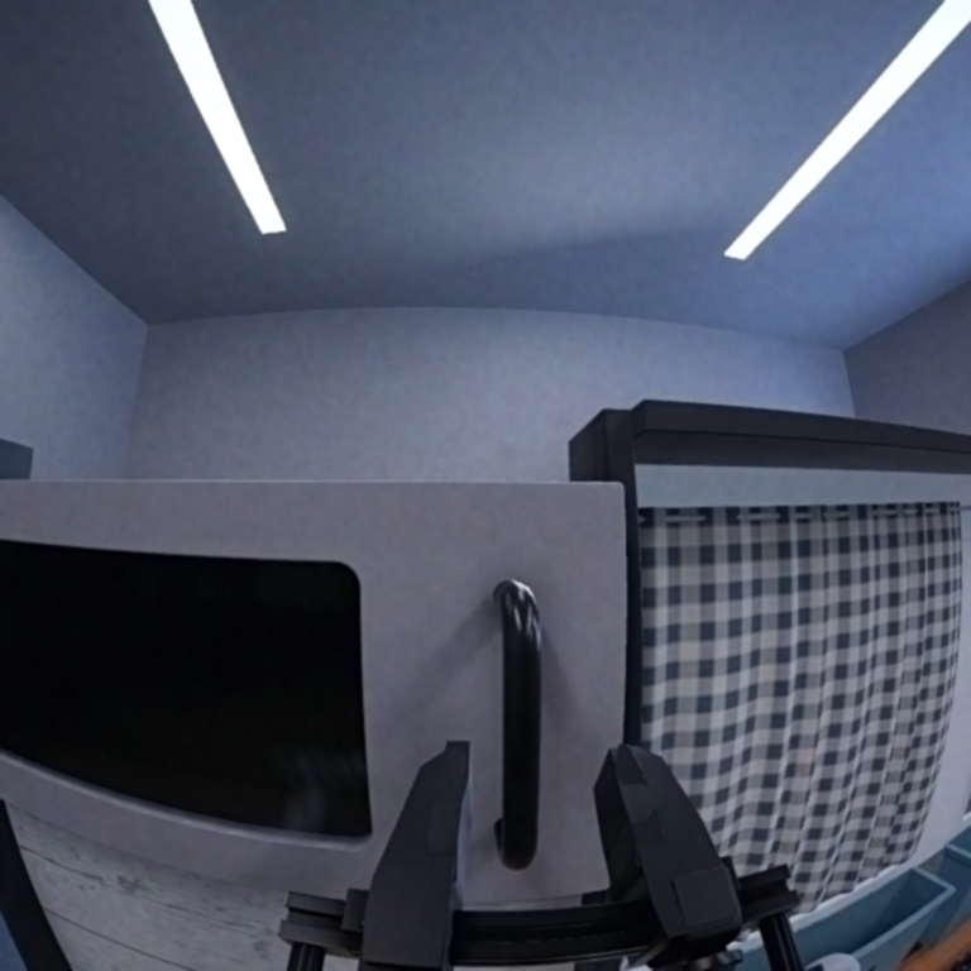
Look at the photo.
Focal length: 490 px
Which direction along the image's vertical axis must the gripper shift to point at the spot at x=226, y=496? up
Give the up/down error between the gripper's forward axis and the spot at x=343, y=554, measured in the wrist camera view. 1.0 inches up
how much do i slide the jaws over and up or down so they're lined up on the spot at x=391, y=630 1.6 inches to the left; 0.2 inches up
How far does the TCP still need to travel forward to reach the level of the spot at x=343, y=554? 2.2 inches
